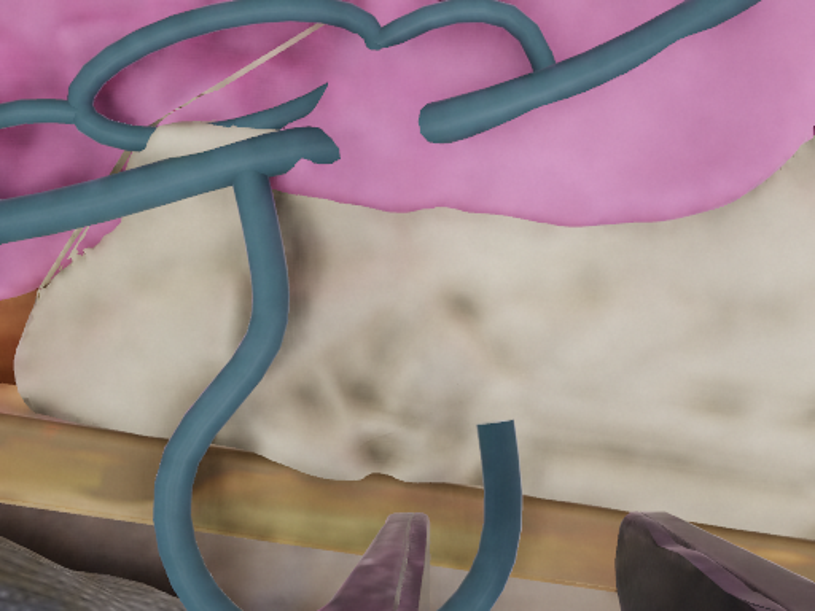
How far apart are the jaw tips and the teal plastic clothes hanger at x=37, y=214, in cm? Digits only. 9.0
Side offset from my fingertips to the spot at x=242, y=376, in cm? left by 4.0
Measure the gap from the fingertips to the spot at x=787, y=414. Report lengths in cm. Digits only. 8.3
So if I just push forward from here, do I pass within 3 centimeters of the spot at x=776, y=361? No.
